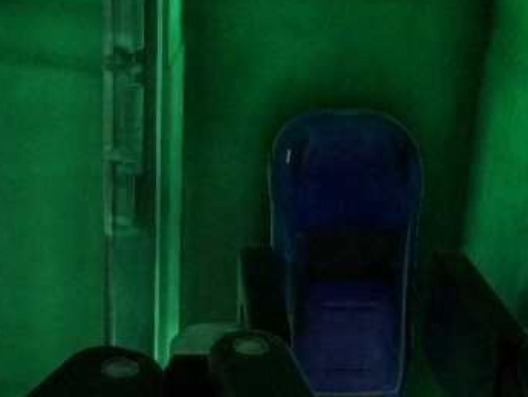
| planar TCP move to the surface at (514, 82) | 1.3 inches to the right, 1.6 inches up |
| the surface at (470, 112) sideways distance from gripper | 1.2 inches to the right |
| Gripper-view vertical move to the surface at (470, 112) | up |
| the surface at (514, 82) axial distance ahead of gripper | 0.5 inches |
| fingertip plane to the surface at (470, 112) | 1.3 inches |
